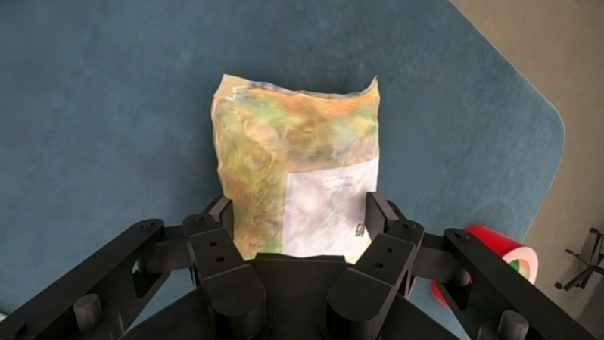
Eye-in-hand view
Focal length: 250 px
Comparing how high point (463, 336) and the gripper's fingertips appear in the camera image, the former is lower.
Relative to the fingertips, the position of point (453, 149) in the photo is higher.
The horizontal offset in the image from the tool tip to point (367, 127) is 37 mm right.
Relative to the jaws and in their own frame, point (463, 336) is 215 mm right, 254 mm down and 130 mm forward.
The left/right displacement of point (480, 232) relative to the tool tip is 186 mm right.
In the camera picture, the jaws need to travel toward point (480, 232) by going down.
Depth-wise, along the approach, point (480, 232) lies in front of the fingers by 101 mm.
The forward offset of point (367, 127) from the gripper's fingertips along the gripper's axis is 6 mm.
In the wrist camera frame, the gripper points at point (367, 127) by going up.
